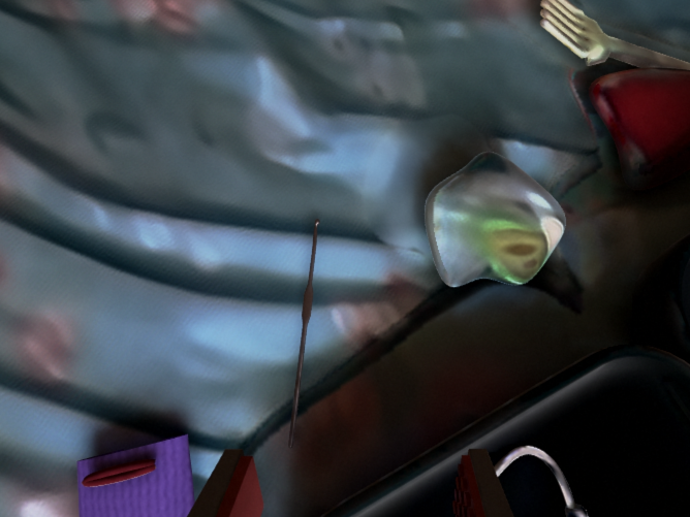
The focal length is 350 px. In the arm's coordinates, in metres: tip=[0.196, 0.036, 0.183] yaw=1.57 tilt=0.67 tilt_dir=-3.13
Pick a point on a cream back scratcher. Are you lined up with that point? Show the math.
Cream back scratcher: at (561, 27)
Where the gripper would land, going straight down: (371, 417)
Gap right in the picture ≈ 0.136 m
Gap up in the picture ≈ 0.271 m
Picture right, in the arm's axes = (cos(yaw), sin(yaw)) = (cos(1.57), sin(1.57)) = (0.001, 1.000)
Picture up, in the arm's axes = (-sin(yaw), cos(yaw)) = (-1.000, 0.001)
Move = gap right × picture right + gap up × picture up = 0.136 × (0.001, 1.000) + 0.271 × (-1.000, 0.001) = (-0.271, 0.136) m
Goal = tip + move = (0.196, 0.036) + (-0.271, 0.136) = (-0.075, 0.172) m
Distance to move = √((-0.271)² + 0.136²) = 0.303 m
Lined up (within 0.02 m)? 0.303 ≥ 0.02, so no
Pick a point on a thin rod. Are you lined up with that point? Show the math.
Thin rod: at (306, 312)
Where the gripper would land, going straight down: (371, 417)
Gap right in the picture ≈ -0.041 m
Gap up in the picture ≈ 0.061 m
Picture right, in the arm's axes = (cos(yaw), sin(yaw)) = (cos(1.57), sin(1.57)) = (0.001, 1.000)
Picture up, in the arm's axes = (-sin(yaw), cos(yaw)) = (-1.000, 0.001)
Move = gap right × picture right + gap up × picture up = -0.041 × (0.001, 1.000) + 0.061 × (-1.000, 0.001) = (-0.061, -0.041) m
Goal = tip + move = (0.196, 0.036) + (-0.061, -0.041) = (0.135, -0.005) m
Distance to move = √((-0.061)² + (-0.041)²) = 0.073 m
Lined up (within 0.02 m)? 0.073 ≥ 0.02, so no
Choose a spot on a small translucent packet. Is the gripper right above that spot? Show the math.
Small translucent packet: at (470, 207)
Where the gripper would land, going straight down: (371, 417)
Gap right in the picture ≈ 0.058 m
Gap up in the picture ≈ 0.121 m
Picture right, in the arm's axes = (cos(yaw), sin(yaw)) = (cos(1.57), sin(1.57)) = (0.001, 1.000)
Picture up, in the arm's axes = (-sin(yaw), cos(yaw)) = (-1.000, 0.001)
Move = gap right × picture right + gap up × picture up = 0.058 × (0.001, 1.000) + 0.121 × (-1.000, 0.001) = (-0.121, 0.058) m
Goal = tip + move = (0.196, 0.036) + (-0.121, 0.058) = (0.075, 0.094) m
Distance to move = √((-0.121)² + 0.058²) = 0.134 m
Lined up (within 0.02 m)? 0.134 ≥ 0.02, so no
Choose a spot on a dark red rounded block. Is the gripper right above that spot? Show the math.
Dark red rounded block: at (682, 107)
Where the gripper would land, going straight down: (371, 417)
Gap right in the picture ≈ 0.202 m
Gap up in the picture ≈ 0.194 m
Picture right, in the arm's axes = (cos(yaw), sin(yaw)) = (cos(1.57), sin(1.57)) = (0.001, 1.000)
Picture up, in the arm's axes = (-sin(yaw), cos(yaw)) = (-1.000, 0.001)
Move = gap right × picture right + gap up × picture up = 0.202 × (0.001, 1.000) + 0.194 × (-1.000, 0.001) = (-0.194, 0.202) m
Goal = tip + move = (0.196, 0.036) + (-0.194, 0.202) = (0.002, 0.238) m
Distance to move = √((-0.194)² + 0.202²) = 0.280 m
Lined up (within 0.02 m)? 0.280 ≥ 0.02, so no
